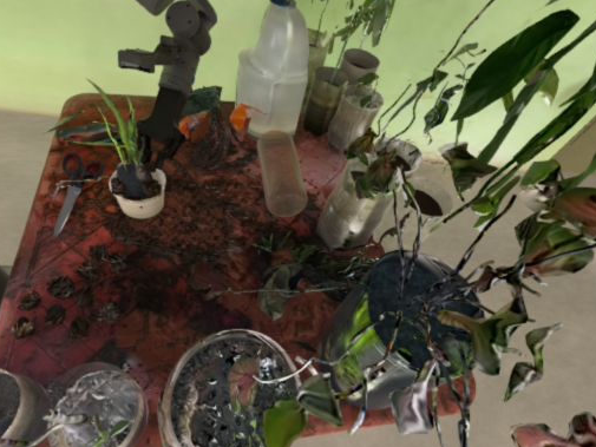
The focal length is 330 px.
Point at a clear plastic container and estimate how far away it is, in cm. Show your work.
Location: (270, 145)
Opposite edges: (269, 130), (291, 216)
Size in pixels = √((291 - 269)² + (216 - 130)²) = 89 px
True size ≈ 20.3 cm
Depth = focal length · true size / size in pixels = 330 · 20.3 / 89 = 75.3 cm
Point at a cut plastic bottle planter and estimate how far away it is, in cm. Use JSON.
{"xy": [77, 405], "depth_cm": 40.5}
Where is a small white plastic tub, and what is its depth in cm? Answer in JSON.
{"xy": [126, 204], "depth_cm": 61.3}
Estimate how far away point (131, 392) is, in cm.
42.0
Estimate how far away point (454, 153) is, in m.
0.385
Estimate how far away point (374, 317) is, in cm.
42.3
